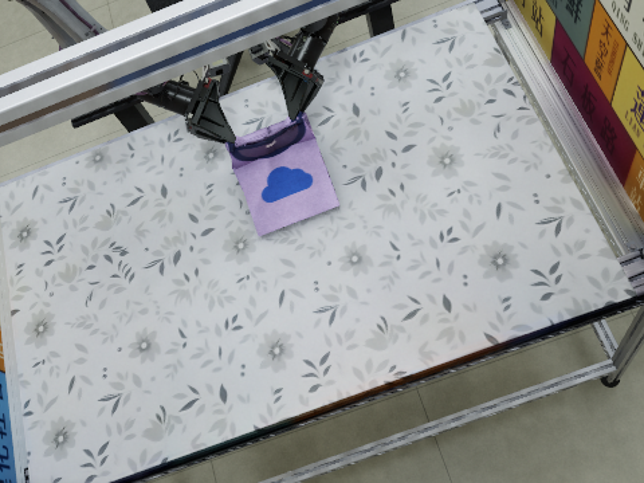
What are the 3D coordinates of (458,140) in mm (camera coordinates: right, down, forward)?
(262, -195, 1428)

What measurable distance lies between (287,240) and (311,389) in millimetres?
293

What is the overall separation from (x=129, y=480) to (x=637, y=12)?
1141 mm

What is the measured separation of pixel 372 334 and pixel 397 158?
35.6 centimetres

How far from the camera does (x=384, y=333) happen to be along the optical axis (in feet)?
4.261

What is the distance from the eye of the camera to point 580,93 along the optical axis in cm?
141.4

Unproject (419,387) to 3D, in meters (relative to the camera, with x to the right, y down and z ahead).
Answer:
(0.263, 0.393, 2.001)

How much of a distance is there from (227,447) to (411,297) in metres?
0.427

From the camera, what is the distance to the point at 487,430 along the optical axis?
75.63 inches

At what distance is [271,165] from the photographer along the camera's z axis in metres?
1.448

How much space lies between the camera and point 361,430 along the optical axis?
1.985 metres

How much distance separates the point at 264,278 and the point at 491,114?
1.772 ft

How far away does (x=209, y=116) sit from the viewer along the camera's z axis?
138.8cm

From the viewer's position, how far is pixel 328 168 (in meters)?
1.460

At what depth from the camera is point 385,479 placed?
75.63 inches

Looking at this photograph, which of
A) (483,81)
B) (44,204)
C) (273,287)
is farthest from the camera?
(44,204)

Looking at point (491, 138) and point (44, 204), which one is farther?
point (44, 204)

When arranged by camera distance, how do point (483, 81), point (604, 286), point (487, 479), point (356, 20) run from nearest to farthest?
point (604, 286) < point (483, 81) < point (487, 479) < point (356, 20)

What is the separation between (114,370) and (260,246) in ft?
1.184

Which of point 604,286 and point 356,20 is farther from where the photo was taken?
point 356,20

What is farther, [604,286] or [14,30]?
[14,30]

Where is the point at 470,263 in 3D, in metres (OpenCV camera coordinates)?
(0.264, 0.039, 1.321)

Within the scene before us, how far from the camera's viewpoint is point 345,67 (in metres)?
1.550
